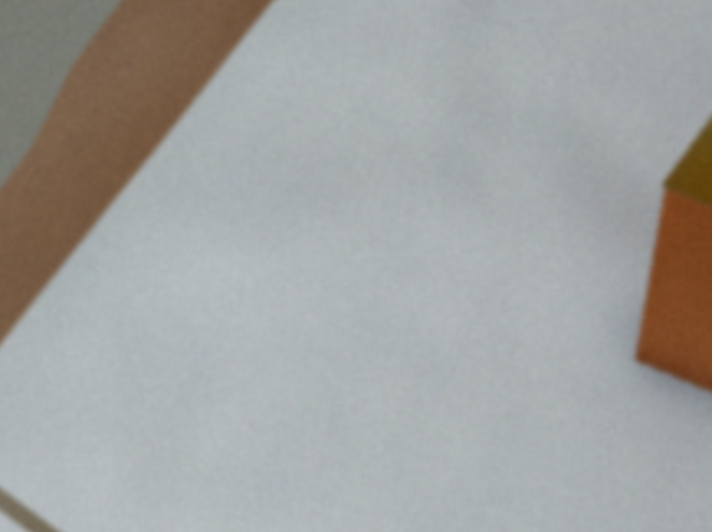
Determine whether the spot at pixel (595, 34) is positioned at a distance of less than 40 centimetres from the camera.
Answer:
No.
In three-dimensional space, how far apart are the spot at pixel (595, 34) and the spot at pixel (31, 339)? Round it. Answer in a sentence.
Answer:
They're about 17 centimetres apart.
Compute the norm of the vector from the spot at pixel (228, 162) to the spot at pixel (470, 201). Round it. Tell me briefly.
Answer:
Approximately 7 centimetres.
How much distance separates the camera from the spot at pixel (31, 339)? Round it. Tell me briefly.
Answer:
About 88 centimetres from the camera.
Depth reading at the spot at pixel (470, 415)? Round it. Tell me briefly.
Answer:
Estimated at 87 centimetres.
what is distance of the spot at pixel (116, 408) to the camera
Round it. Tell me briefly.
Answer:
88 centimetres.
